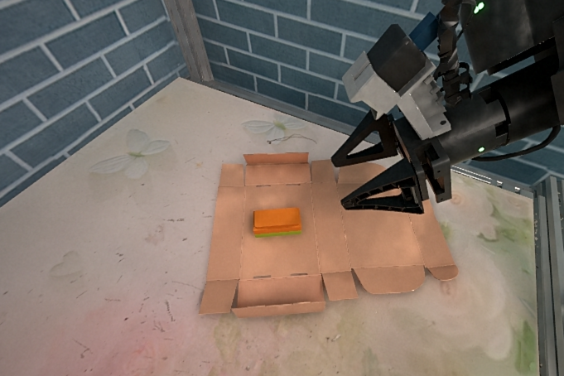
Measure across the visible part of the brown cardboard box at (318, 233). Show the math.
True span ≈ 31.9 cm
Edges: (212, 236), (441, 230)
Span in pixels = √((441 - 212)² + (236 - 230)²) = 229 px
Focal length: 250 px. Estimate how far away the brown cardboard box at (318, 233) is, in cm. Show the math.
Distance from the camera = focal length × true span / span in pixels = 250 × 31.9 / 229 = 34.8 cm
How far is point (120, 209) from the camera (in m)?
0.351
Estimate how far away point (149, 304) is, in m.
0.289
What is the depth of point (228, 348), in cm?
27.1
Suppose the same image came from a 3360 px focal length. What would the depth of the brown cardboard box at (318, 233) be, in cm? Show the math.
Distance from the camera = focal length × true span / span in pixels = 3360 × 31.9 / 229 = 468.1 cm
